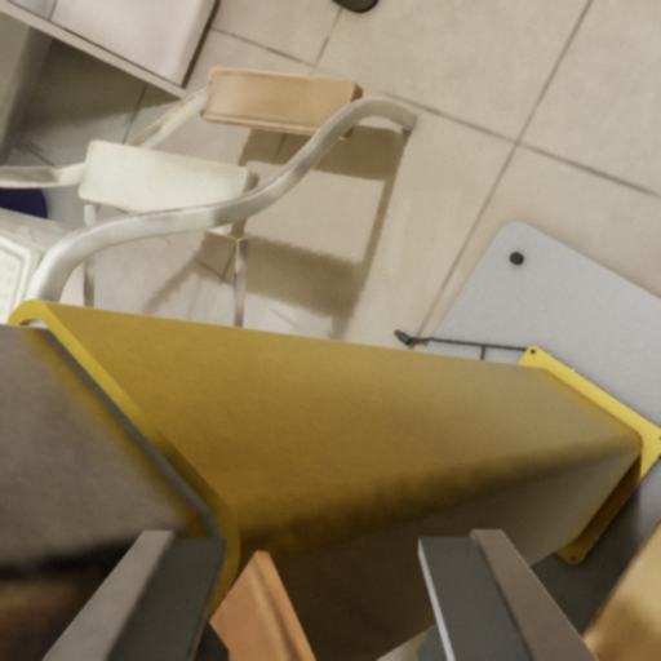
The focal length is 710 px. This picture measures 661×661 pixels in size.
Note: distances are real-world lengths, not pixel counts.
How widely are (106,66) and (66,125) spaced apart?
0.16 meters

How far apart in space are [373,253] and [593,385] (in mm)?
385

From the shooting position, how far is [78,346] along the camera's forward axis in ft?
0.92

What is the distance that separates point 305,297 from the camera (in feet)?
3.75

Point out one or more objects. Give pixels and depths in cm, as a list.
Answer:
- step stool [43, 274]: 59.3 cm

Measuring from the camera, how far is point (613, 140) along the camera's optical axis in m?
0.90

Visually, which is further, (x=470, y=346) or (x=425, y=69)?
(x=425, y=69)

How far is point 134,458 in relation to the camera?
244mm

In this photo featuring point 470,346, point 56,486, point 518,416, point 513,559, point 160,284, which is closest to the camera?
point 513,559

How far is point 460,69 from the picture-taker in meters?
1.02

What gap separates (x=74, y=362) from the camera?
28.3 cm

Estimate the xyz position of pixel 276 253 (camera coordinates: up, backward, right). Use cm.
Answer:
(12.9, -118.2, -9.0)

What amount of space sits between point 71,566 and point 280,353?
0.720 feet

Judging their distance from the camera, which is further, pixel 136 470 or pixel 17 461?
pixel 136 470

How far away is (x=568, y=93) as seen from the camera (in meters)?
0.93

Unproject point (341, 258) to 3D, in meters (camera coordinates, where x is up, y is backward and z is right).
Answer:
(0.113, -1.110, 0.017)

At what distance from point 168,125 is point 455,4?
17.92 inches

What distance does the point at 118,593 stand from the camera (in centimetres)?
8.3
